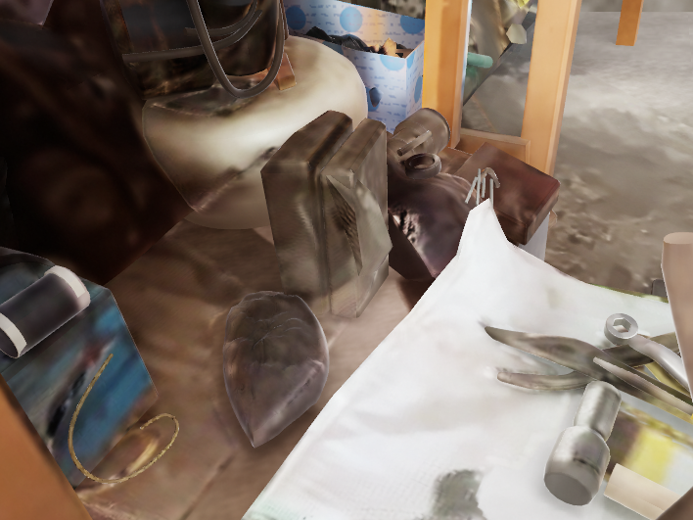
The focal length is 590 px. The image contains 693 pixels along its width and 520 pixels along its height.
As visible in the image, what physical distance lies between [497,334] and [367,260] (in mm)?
162

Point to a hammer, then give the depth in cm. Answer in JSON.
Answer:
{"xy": [567, 466], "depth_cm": 32.3}

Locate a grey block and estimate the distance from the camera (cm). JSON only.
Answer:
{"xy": [349, 220], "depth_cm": 52.7}

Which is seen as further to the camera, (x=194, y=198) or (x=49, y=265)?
(x=194, y=198)

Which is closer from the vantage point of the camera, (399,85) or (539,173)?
(539,173)

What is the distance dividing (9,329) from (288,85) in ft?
1.417

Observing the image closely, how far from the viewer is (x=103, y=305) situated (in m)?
0.474

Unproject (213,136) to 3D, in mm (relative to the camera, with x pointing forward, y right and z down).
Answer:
(685, -152, -142)

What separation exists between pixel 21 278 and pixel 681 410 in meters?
0.475

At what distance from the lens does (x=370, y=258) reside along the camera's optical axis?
1.845 ft

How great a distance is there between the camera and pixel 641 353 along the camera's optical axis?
38.7 centimetres

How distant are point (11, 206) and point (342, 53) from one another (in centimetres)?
50.3

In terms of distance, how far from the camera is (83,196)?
2.055 feet

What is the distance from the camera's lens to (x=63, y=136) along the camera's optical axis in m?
0.630

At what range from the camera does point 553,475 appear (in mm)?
326

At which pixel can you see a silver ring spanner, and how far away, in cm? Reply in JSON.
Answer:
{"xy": [671, 361], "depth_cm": 37.1}

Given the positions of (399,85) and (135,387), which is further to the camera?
(399,85)

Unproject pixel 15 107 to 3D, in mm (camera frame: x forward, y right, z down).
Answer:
(609, -336, -155)

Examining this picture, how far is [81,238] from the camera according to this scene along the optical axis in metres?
0.626

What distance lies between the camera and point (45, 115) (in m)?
0.623
